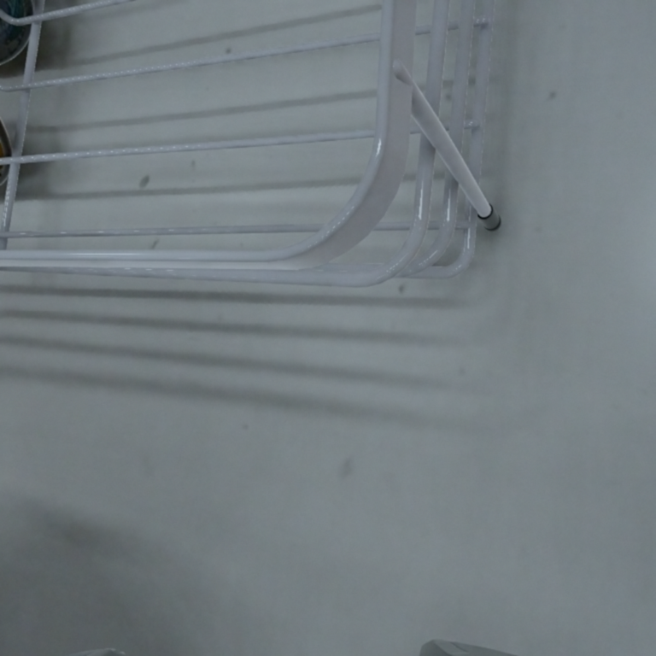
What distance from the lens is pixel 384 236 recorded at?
0.254m

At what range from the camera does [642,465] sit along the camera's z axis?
8.14 inches

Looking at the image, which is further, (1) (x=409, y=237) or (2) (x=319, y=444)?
(2) (x=319, y=444)

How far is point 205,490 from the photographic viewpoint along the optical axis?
27.6 centimetres

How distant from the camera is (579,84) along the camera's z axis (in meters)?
0.229

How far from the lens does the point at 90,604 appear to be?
295 millimetres

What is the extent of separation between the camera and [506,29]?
0.242 meters

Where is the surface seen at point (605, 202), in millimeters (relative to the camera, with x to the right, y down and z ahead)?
(79, -36, 221)

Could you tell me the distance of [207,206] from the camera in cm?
29.2

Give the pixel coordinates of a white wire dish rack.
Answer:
(391, 161)

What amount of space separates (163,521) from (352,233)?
18.8 centimetres

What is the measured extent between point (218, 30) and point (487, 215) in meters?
0.147

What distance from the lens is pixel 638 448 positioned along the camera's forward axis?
8.18 inches

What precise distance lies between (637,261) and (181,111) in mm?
182

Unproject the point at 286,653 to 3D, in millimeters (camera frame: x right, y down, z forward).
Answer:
(-13, 106, 252)

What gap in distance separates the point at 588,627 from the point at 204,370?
0.498 ft

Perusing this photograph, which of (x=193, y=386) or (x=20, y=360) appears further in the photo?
(x=20, y=360)

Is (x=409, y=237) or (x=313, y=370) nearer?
(x=409, y=237)
